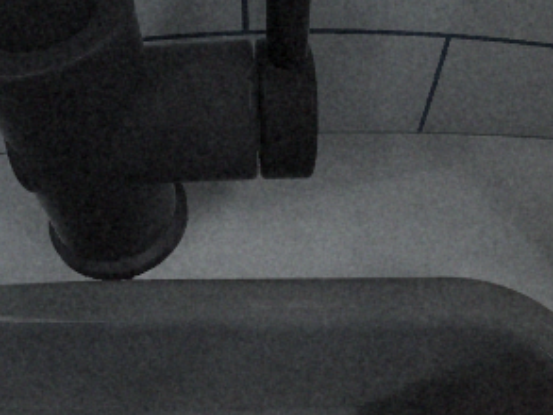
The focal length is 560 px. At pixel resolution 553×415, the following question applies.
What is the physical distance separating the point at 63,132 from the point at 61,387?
0.094 meters

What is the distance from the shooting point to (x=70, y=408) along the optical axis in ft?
0.554

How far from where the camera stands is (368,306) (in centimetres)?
12.5

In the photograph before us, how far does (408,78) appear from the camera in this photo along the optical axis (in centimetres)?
14.4

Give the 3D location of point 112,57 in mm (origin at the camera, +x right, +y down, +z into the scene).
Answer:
(-26, -25, 87)

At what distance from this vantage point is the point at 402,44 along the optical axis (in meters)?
0.135

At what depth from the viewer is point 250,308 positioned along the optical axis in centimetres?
12.4

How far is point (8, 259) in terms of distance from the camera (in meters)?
0.136

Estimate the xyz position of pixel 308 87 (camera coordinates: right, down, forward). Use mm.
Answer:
(6, -22, 100)

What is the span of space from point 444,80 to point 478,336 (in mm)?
67

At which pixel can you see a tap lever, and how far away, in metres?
(285, 76), 0.100 metres

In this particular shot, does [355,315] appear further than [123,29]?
Yes

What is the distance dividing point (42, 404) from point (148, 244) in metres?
0.080

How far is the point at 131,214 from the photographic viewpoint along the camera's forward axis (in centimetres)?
11.8

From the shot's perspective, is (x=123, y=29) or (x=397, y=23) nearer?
(x=123, y=29)

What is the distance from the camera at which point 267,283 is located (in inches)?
5.02
